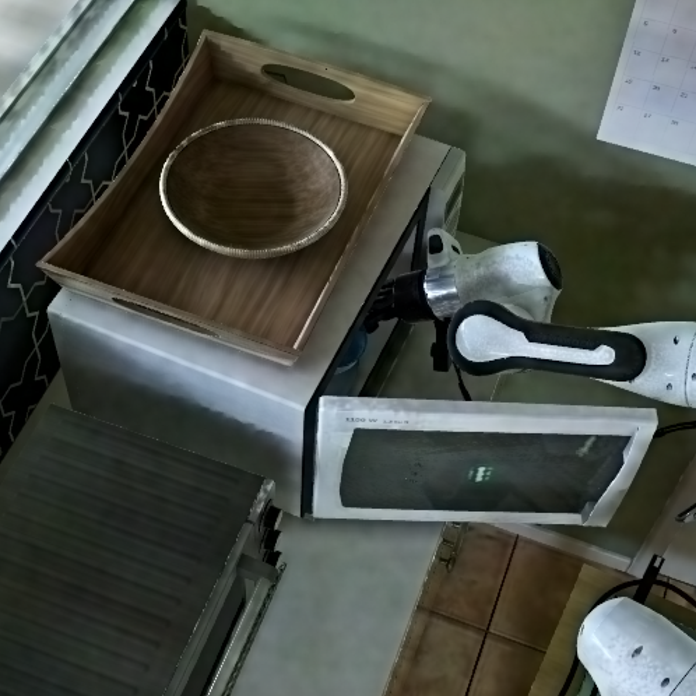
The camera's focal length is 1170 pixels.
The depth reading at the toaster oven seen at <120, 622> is 1.3 m.
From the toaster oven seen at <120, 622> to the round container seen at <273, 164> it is 0.7 m.
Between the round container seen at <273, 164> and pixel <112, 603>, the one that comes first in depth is pixel <112, 603>.
